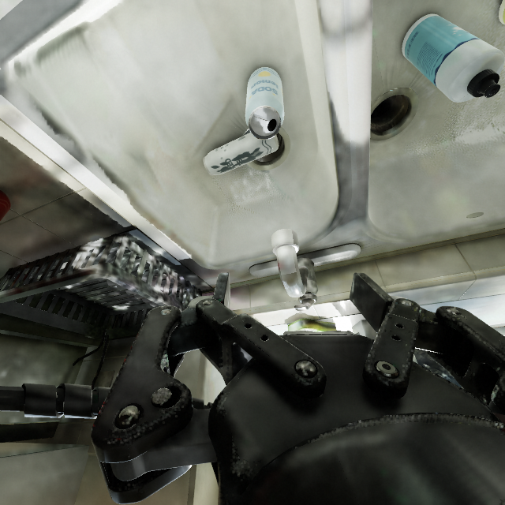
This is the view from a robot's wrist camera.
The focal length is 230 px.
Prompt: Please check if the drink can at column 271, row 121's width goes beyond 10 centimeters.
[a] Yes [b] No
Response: [b]

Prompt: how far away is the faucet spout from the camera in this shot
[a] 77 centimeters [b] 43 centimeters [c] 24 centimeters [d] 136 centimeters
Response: [c]

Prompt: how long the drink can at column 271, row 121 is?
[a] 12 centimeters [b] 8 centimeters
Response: [a]

